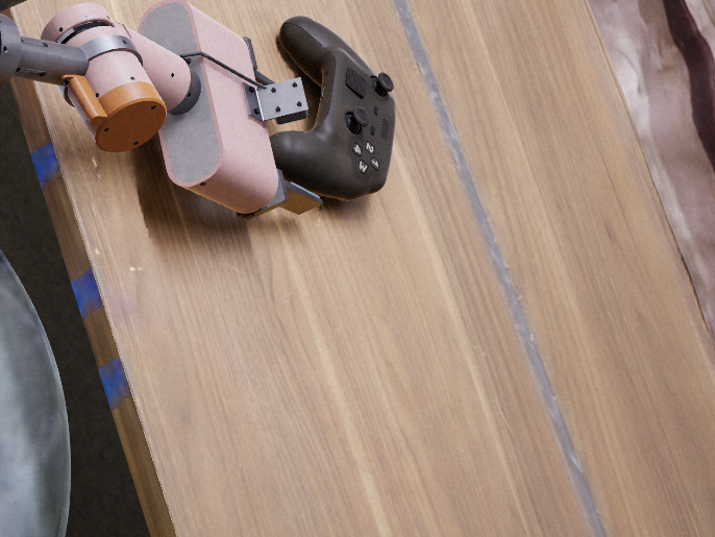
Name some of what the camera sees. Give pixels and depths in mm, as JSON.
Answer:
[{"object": "black game controller", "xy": [340, 144], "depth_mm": 2702}]

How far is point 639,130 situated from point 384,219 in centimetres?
41.3

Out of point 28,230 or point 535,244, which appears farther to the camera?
point 28,230

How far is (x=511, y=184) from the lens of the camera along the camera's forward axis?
2.93m

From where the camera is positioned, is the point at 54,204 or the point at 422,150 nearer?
the point at 54,204

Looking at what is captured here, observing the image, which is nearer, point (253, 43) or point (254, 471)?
point (254, 471)

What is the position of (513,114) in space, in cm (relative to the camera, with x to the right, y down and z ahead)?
(13.1, -12.9, 298.2)

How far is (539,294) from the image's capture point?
288.9cm

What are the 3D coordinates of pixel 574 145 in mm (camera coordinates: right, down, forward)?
(185, -105, 3031)

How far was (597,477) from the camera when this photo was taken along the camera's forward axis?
9.298 feet

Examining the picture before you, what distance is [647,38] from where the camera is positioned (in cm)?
310.9

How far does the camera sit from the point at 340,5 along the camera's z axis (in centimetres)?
286.5

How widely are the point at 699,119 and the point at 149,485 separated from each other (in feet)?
2.55

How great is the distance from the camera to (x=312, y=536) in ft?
8.33

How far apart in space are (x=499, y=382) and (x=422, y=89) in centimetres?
26.4

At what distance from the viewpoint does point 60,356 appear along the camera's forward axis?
3789 mm

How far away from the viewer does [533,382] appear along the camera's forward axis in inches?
111.30

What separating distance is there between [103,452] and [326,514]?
48.59 inches
